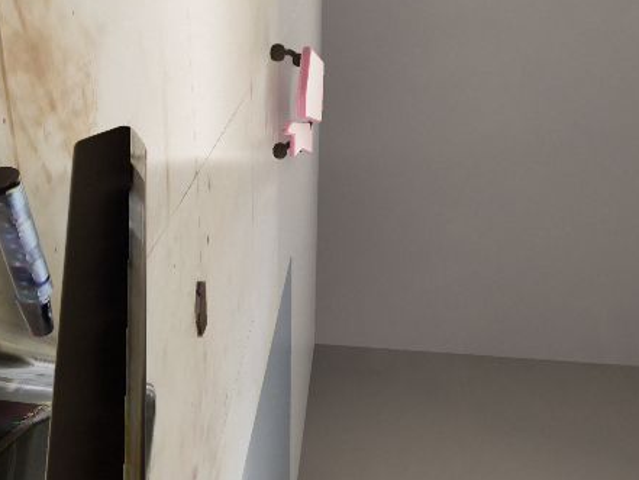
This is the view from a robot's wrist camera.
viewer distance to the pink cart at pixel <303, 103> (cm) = 190
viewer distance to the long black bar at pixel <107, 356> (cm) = 29
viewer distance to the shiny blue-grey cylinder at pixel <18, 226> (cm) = 50
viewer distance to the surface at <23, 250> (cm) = 51
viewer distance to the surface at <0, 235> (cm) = 50
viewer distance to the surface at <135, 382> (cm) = 29
